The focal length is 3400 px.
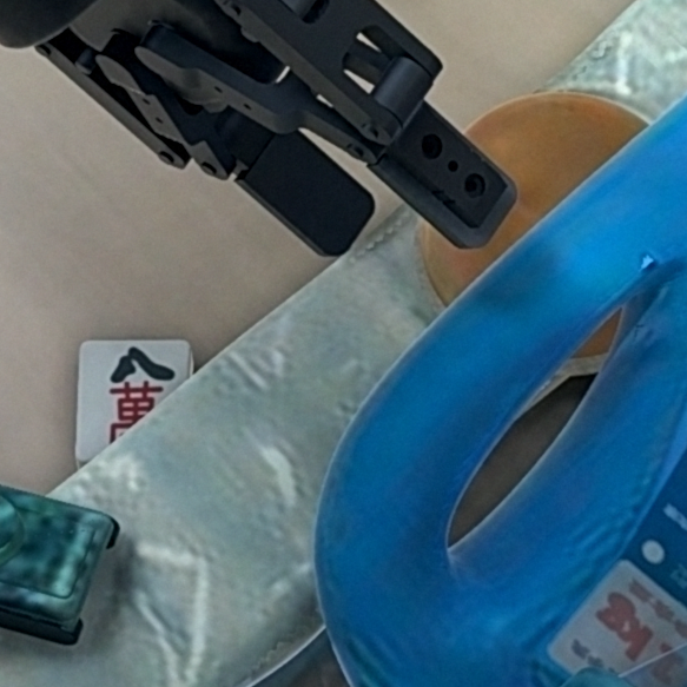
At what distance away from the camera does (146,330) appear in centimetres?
104.3

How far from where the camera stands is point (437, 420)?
0.905 m

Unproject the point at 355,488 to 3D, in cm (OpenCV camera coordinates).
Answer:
(0.3, 3.9, 90.9)

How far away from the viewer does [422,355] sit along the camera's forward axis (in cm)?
91.9

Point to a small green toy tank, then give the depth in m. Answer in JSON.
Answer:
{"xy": [22, 568], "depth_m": 0.957}

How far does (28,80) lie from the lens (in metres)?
1.091

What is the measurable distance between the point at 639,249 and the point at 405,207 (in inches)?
5.47

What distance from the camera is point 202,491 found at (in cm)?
98.4

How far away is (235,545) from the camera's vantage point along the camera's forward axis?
97.7cm

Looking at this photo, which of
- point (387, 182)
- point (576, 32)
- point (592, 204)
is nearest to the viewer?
point (387, 182)

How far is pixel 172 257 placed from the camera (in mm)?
1056

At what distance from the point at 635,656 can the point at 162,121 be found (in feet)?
0.637

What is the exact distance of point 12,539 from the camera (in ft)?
3.132

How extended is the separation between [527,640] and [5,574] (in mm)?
152

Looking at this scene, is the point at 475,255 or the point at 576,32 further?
the point at 576,32

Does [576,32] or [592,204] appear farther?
[576,32]

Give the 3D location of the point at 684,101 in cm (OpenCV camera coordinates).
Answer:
(9.7, -6.9, 96.7)

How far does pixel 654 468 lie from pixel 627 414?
0.020 meters
